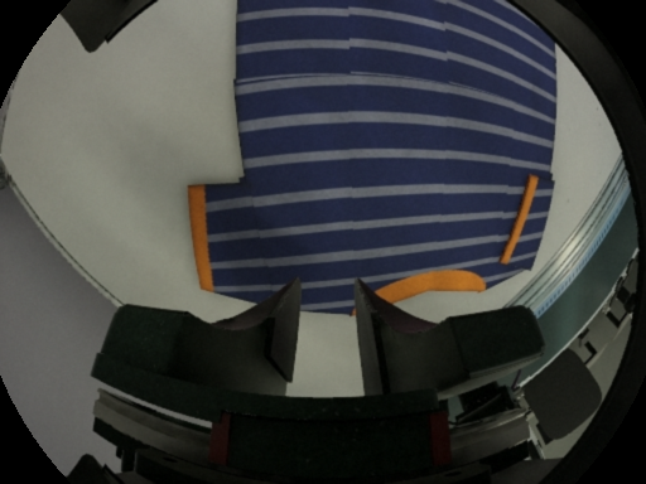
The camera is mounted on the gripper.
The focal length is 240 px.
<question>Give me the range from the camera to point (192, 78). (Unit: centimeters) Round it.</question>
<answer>12 centimeters</answer>
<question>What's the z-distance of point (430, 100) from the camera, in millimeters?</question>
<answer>140 millimeters</answer>
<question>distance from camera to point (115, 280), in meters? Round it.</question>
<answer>0.20 meters</answer>
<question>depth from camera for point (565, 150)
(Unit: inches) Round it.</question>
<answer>6 inches</answer>
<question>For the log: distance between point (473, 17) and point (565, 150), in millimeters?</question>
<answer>186 millimeters</answer>
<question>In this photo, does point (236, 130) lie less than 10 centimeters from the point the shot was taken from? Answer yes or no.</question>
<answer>no</answer>
